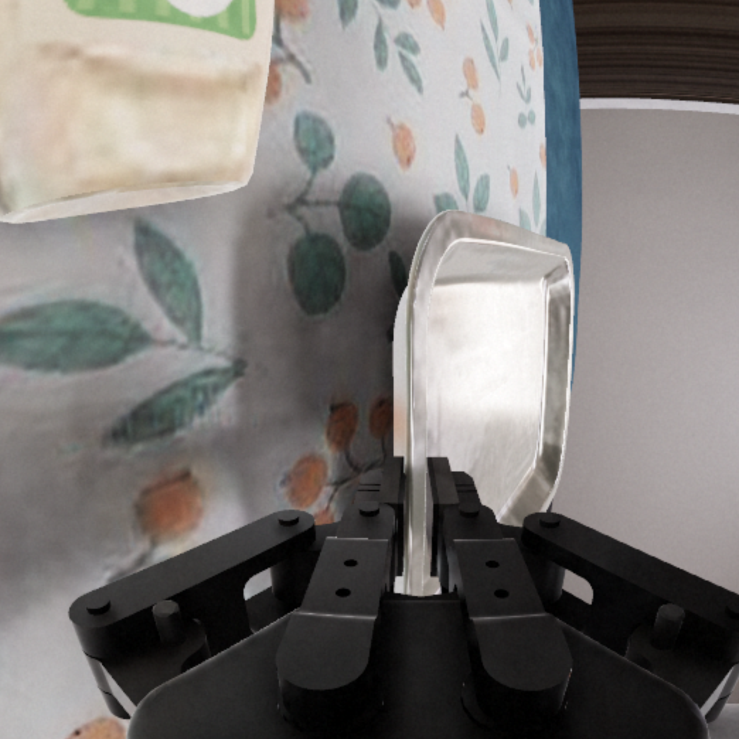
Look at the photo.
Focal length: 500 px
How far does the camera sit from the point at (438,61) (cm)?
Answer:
22.7 cm.
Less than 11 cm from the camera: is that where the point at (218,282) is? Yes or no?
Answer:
No.
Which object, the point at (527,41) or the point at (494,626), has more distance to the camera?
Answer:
The point at (527,41).
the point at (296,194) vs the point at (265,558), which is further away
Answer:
The point at (296,194).
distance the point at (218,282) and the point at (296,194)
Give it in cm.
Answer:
4.4 cm.
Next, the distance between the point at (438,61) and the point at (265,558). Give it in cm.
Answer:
24.6 cm.
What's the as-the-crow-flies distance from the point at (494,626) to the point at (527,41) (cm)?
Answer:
44.5 cm.
